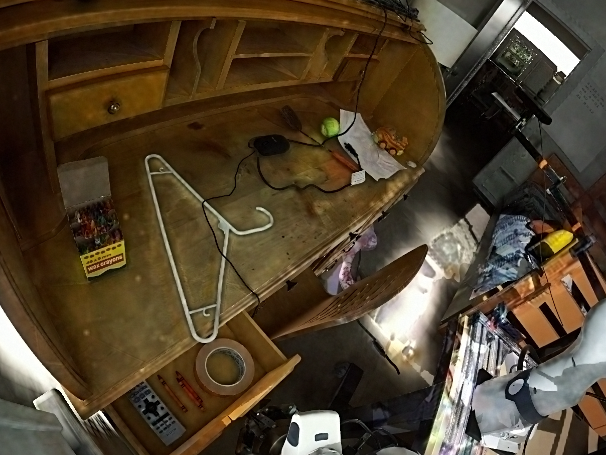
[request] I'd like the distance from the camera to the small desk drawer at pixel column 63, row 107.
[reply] 343 mm.
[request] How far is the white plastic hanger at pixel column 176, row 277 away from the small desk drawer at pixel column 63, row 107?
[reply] 325 mm.
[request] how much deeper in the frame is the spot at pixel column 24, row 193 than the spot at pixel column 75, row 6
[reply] 200 mm.
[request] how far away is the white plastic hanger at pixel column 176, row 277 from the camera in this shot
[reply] 501 mm.
